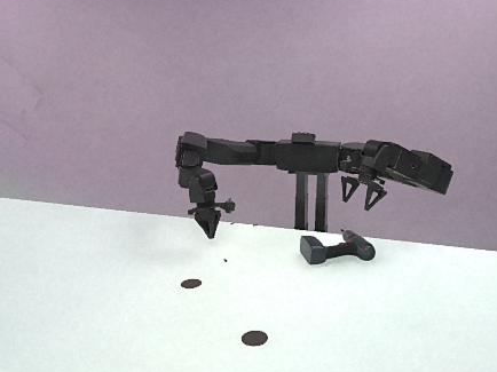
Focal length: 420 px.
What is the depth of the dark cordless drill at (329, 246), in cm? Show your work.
Actual span ≈ 21.2 cm
Endpoints: (300, 249), (370, 243)
Apparent span = √((370 − 300)² + (249 − 243)²) = 70 px
Distance from the camera = focal length × actual span / apparent span = 420 × 21.2 / 70 = 127.2 cm
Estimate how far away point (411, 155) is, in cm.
130.6
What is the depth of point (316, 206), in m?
1.88
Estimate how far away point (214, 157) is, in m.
1.61
